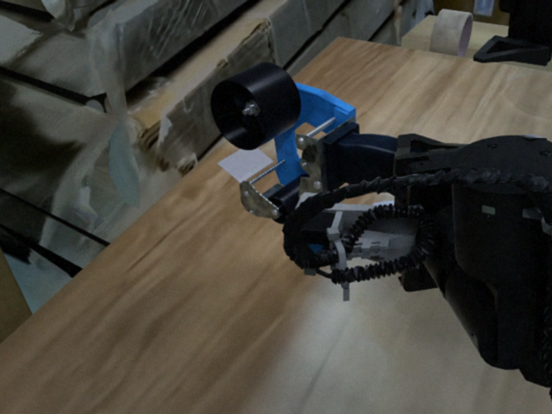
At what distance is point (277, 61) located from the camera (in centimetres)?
135.0

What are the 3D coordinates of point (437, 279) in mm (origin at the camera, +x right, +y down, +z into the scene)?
(103, 46, 383)

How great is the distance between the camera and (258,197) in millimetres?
589

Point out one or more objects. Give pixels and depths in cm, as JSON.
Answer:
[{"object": "beige tape roll", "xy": [448, 28], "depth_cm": 100.2}]

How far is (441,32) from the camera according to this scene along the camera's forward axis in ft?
3.308

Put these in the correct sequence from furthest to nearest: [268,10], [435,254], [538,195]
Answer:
[268,10] > [435,254] > [538,195]

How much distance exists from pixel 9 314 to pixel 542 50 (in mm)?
1097

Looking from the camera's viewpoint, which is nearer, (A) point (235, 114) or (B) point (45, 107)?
(A) point (235, 114)

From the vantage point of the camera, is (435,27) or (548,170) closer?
(548,170)

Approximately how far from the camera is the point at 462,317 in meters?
0.351

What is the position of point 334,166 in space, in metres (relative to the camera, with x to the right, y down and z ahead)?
(0.050, -0.034, 0.517)

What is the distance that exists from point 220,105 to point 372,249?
24.1 cm

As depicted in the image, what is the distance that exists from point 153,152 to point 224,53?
0.843ft

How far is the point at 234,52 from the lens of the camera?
1199 millimetres

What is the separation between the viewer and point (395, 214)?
39.0 centimetres

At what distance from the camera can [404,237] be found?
0.411 meters

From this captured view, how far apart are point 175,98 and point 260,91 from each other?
603mm

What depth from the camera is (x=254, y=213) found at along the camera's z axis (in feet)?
1.986
